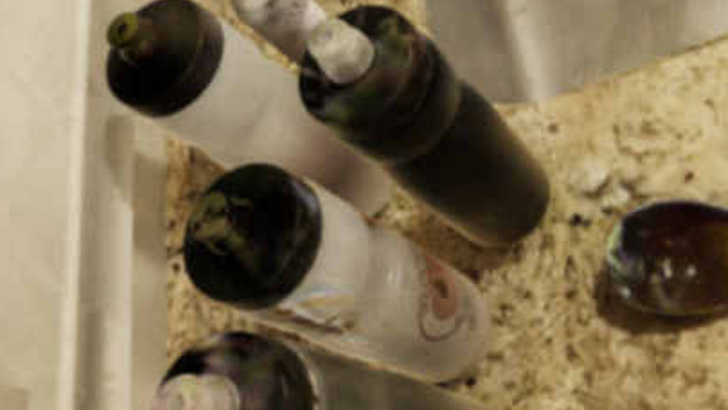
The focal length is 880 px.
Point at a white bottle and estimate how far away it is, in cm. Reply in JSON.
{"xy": [365, 319], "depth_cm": 44.2}
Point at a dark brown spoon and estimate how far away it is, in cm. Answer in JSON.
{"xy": [649, 268], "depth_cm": 52.8}
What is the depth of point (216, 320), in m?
0.555
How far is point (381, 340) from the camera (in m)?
0.463
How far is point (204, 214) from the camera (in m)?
0.380
